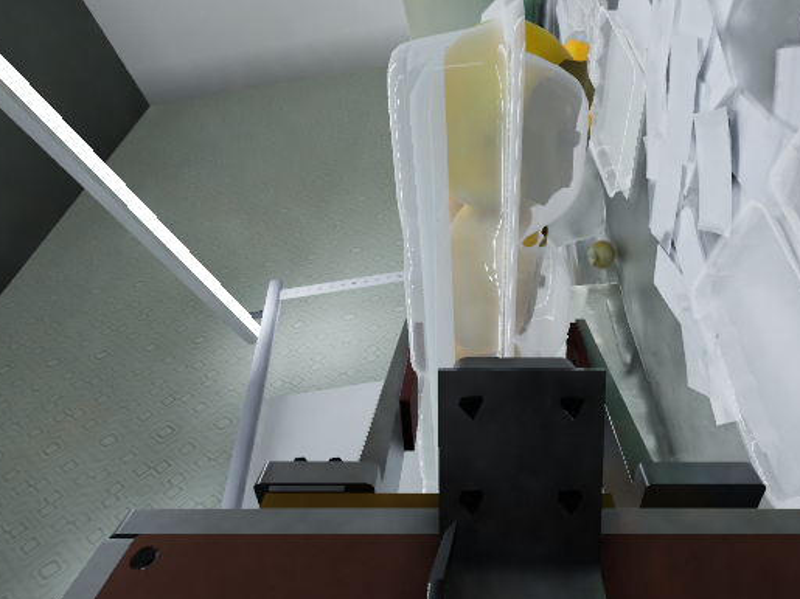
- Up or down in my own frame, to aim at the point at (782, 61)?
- Up.
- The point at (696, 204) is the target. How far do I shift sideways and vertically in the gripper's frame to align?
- Right: 23.1 cm; down: 6.3 cm.
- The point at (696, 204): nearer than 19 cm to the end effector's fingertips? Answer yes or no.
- No.
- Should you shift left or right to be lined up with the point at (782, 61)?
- Right.
